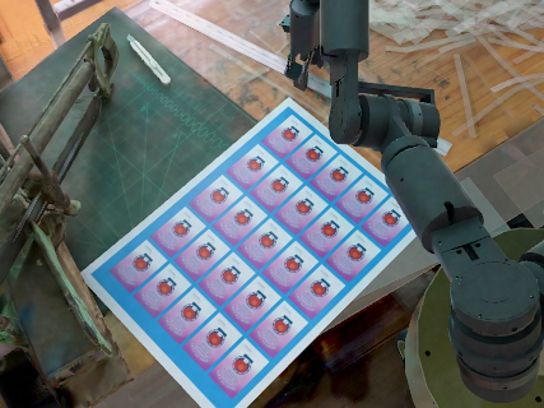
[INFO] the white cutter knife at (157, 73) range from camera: 129 cm
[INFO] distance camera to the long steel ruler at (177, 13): 136 cm
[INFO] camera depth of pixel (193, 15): 136 cm
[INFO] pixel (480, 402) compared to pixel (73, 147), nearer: pixel (73, 147)
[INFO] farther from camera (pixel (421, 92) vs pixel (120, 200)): pixel (120, 200)
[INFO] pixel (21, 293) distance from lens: 103 cm
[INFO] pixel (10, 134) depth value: 124 cm
